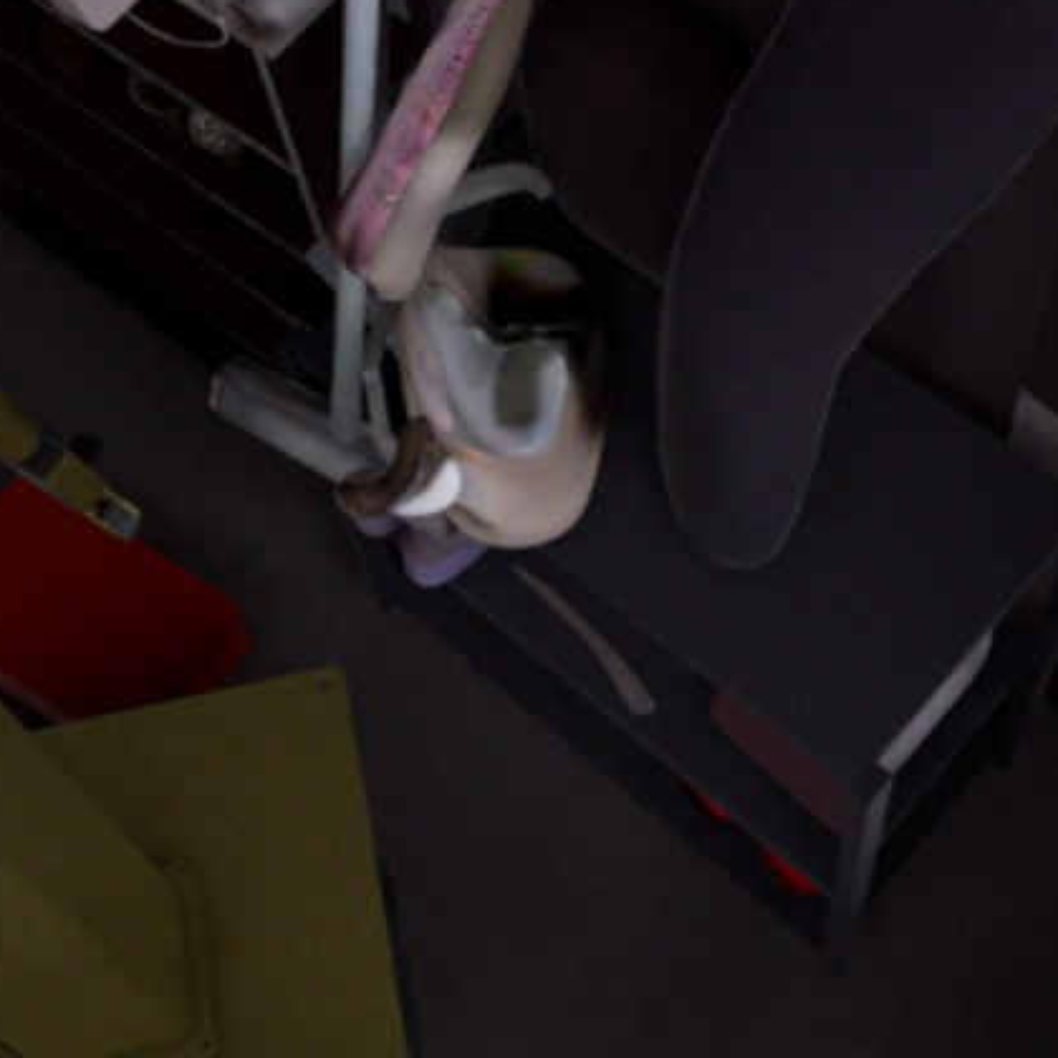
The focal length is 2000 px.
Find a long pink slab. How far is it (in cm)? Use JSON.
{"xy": [397, 185], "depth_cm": 140.8}
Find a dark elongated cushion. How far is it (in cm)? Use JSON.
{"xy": [907, 147], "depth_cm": 125.8}
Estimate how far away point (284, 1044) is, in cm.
174.6
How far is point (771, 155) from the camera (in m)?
1.330
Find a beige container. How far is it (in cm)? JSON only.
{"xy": [529, 385], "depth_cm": 146.1}
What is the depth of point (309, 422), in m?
1.730
